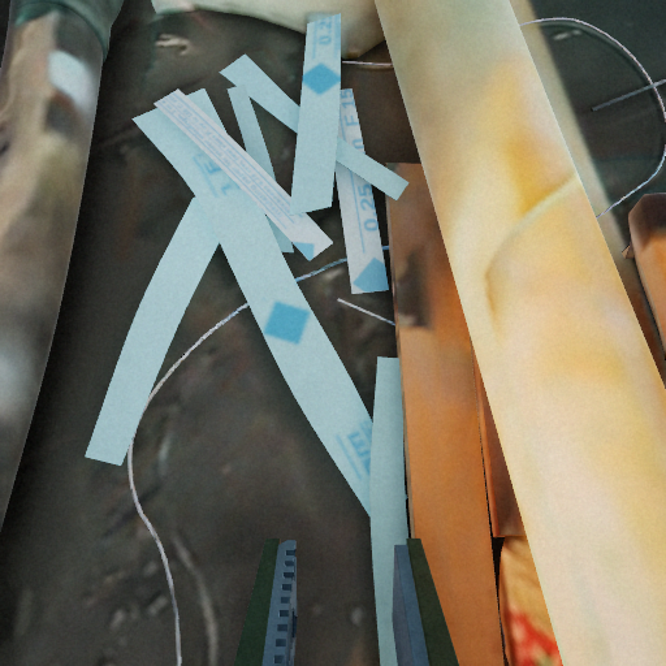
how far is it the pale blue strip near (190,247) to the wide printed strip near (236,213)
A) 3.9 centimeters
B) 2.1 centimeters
B
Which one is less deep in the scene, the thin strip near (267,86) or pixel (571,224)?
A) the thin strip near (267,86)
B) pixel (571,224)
B
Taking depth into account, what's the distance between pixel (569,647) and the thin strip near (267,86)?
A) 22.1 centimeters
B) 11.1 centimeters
A
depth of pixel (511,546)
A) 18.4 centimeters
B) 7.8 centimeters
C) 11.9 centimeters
A
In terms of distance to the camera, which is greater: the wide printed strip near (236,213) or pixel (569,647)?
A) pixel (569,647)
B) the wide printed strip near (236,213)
B
